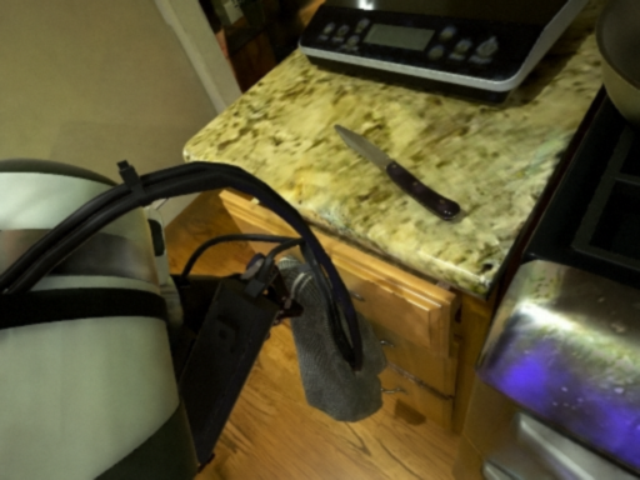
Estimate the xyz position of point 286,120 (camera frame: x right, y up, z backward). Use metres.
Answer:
(-0.042, 0.151, -0.469)

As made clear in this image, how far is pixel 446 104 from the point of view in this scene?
16.10 inches

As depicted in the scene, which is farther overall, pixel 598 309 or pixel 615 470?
pixel 615 470

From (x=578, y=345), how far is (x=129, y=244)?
0.833 ft

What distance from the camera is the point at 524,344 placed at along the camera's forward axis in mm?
240

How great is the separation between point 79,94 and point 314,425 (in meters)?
1.507

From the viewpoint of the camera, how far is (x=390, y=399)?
1116mm

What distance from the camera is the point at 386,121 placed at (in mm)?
417

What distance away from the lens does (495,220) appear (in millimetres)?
304

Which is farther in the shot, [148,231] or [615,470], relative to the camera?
[615,470]

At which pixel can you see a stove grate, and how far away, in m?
(588, 251), 0.239 m

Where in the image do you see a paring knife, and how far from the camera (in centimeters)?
(440, 208), 30.5 centimeters

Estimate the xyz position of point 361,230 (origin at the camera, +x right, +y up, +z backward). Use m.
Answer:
(0.038, 0.008, -0.336)

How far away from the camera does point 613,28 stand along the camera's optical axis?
12.49 inches

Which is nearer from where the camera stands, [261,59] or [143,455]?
[143,455]

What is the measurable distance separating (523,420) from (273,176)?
0.317 meters

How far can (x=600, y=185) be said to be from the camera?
266 millimetres

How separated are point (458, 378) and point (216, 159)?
19.82 inches

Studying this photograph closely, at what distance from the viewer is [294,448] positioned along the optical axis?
1104mm
